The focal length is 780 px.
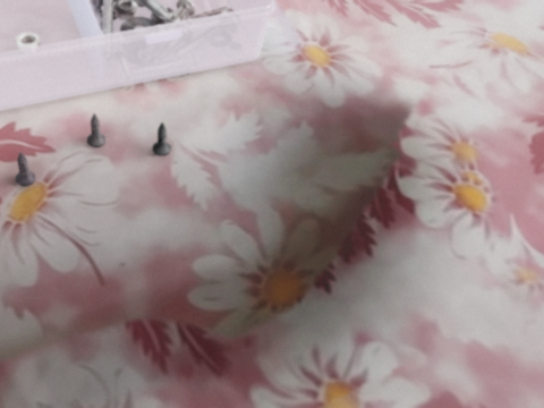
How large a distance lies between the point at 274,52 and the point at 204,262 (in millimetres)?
130

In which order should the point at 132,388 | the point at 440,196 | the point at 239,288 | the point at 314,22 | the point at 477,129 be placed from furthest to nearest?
the point at 314,22 > the point at 477,129 > the point at 440,196 > the point at 239,288 > the point at 132,388

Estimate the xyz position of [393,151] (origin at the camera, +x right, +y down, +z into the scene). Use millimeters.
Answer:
(54, -24, 353)

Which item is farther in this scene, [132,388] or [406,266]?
[406,266]

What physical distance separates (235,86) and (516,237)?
142 mm

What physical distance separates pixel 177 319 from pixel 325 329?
0.06 m

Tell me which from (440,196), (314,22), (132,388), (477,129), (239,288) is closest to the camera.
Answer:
(132,388)

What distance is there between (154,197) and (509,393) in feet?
0.51

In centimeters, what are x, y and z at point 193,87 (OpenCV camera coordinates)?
(-3.7, -5.4, 36.3)

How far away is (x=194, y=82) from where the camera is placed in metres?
0.37

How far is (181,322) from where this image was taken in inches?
11.27

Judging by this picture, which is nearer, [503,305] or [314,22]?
[503,305]

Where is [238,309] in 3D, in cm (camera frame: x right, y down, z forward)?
(-1.2, 4.0, 29.2)

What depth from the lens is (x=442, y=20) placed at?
0.42 m

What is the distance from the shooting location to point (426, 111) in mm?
372

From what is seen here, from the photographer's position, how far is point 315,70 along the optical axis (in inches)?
14.99

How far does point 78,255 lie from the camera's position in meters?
0.30

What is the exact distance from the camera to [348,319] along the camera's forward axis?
0.30 meters

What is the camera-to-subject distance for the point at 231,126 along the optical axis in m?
0.35

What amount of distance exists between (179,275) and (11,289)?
62mm

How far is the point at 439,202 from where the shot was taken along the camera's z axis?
337 millimetres

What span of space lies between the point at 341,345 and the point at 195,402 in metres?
0.06

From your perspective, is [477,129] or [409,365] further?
[477,129]
